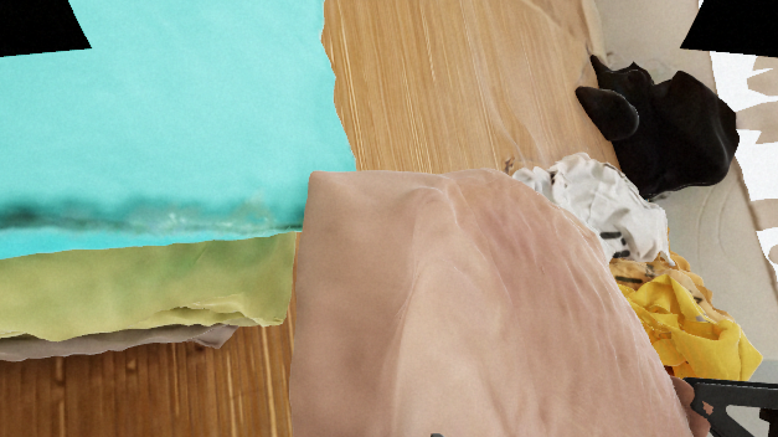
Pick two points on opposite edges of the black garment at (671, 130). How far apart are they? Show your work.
Real size: about 38.2 cm
Opposite edges: (631, 64), (705, 186)
Size in pixels = sqrt((705 - 631)^2 + (186 - 64)^2) = 143 px
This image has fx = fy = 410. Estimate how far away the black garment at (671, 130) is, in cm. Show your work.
Depth = focal length * real size / size in pixels = 410 * 38.2 / 143 = 109.5 cm
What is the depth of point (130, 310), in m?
0.157
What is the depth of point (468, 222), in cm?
18.4
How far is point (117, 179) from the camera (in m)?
0.134
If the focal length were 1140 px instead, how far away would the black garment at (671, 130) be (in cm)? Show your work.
Depth = focal length * real size / size in pixels = 1140 * 38.2 / 143 = 304.5 cm
